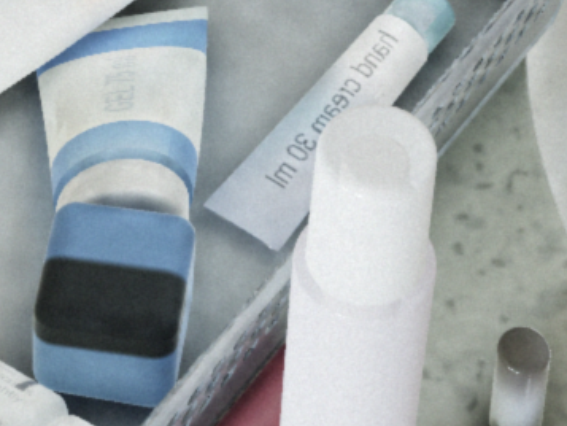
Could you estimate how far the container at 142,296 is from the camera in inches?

approximately 29.7 inches

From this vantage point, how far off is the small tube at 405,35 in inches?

approximately 32.5 inches

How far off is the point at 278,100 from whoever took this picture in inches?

approximately 32.8 inches

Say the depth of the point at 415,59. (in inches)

approximately 32.6 inches

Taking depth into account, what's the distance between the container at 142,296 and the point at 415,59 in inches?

approximately 4.4 inches

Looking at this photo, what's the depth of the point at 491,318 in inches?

approximately 31.6 inches

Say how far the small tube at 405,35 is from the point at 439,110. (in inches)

approximately 1.4 inches

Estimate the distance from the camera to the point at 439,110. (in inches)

approximately 31.3 inches

